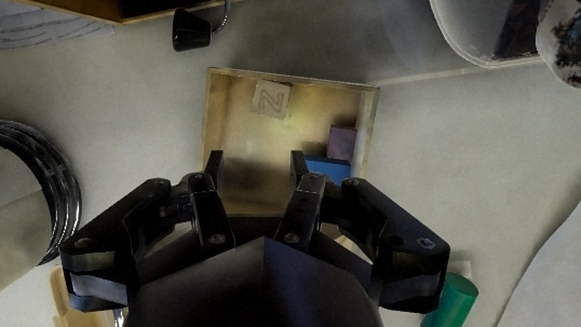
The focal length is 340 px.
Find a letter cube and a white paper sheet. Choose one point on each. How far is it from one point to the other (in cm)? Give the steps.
Letter cube: pixel (274, 93), depth ≈ 28.5 cm
White paper sheet: pixel (561, 299), depth ≈ 30.9 cm
Offset across the image ≈ 32.1 cm
Depth offset = 30.9 - 28.5 = 2.4 cm
Total distance = √(offset across the image² + depth offset²) = √(32.1² + 2.4²) = 32.2 cm
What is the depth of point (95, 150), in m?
0.36
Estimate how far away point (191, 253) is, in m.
0.12
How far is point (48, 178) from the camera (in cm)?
33.7
